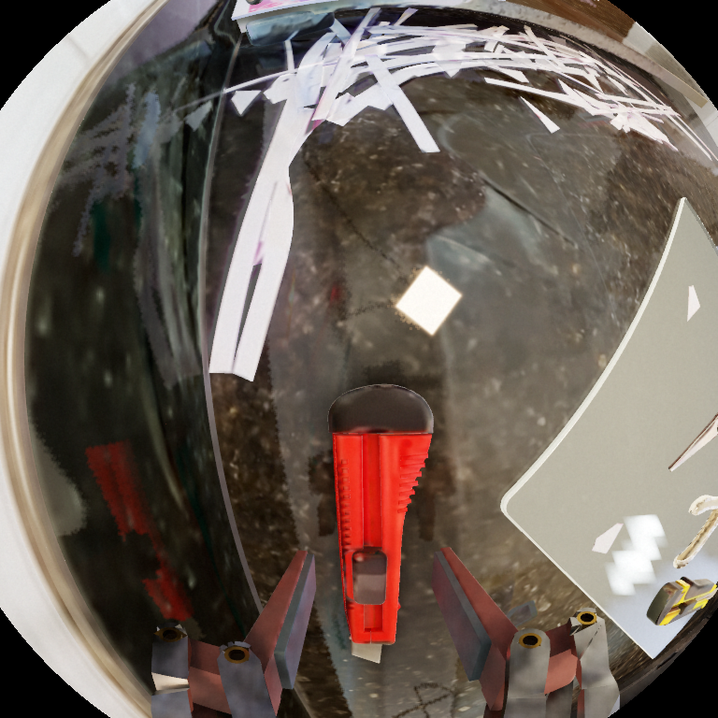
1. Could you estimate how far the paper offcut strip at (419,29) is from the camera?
Approx. 13.9 cm
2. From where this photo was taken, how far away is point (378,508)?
Approx. 12.2 cm
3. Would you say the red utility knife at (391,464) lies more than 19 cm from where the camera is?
No
